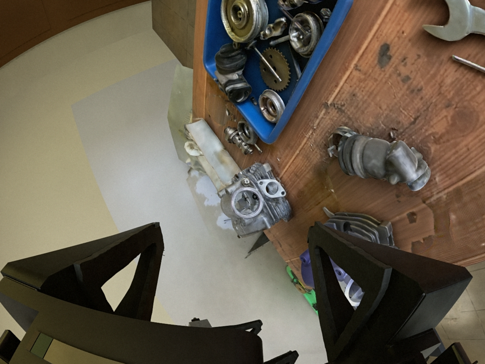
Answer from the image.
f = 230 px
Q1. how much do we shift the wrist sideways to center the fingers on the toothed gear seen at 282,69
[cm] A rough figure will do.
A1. 5 centimeters to the right

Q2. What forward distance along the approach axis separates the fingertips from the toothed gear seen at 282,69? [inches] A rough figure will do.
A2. 8 inches

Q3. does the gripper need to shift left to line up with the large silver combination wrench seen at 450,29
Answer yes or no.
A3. No

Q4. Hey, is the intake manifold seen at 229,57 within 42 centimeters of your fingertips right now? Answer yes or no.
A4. Yes

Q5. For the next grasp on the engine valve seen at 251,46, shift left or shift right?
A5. Right

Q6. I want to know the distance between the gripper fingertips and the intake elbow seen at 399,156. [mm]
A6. 140 millimeters

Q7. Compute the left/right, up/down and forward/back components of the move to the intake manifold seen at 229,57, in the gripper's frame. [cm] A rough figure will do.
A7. 1 centimeter to the left, then 11 centimeters up, then 23 centimeters forward

